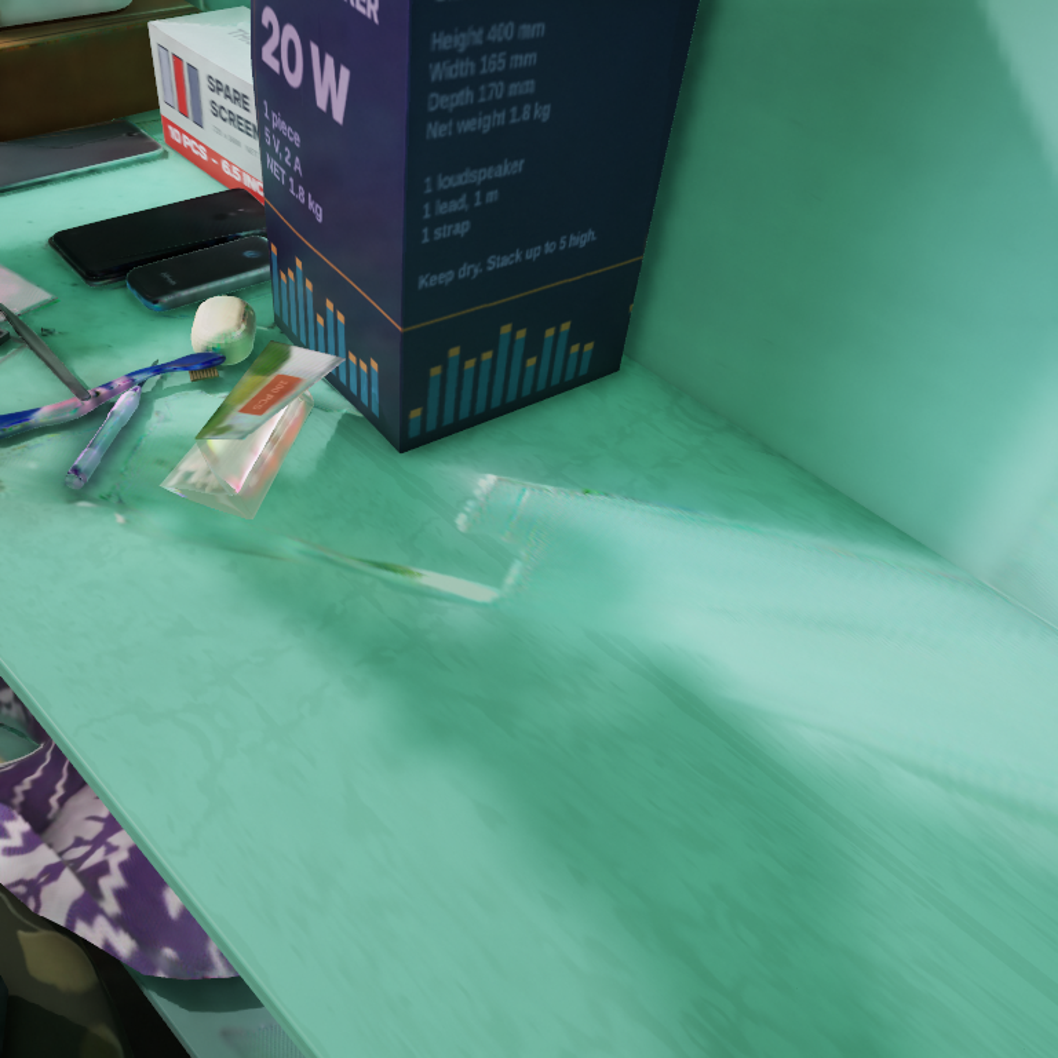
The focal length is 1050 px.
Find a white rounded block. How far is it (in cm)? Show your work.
Pixel: (229, 327)
Opposite edges: (191, 330), (255, 330)
Size in pixels = 255 - 191 = 64 px
Actual size: about 4.2 cm
Depth = focal length * actual size / size in pixels = 1050 * 4.2 / 64 = 68.9 cm
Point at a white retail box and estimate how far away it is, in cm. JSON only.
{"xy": [200, 119], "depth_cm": 87.9}
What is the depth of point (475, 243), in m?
0.602
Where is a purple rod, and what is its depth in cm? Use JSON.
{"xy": [91, 451], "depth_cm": 62.7}
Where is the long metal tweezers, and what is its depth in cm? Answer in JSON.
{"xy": [24, 335], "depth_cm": 69.8}
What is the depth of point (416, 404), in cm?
65.5
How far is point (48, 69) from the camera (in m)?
0.891
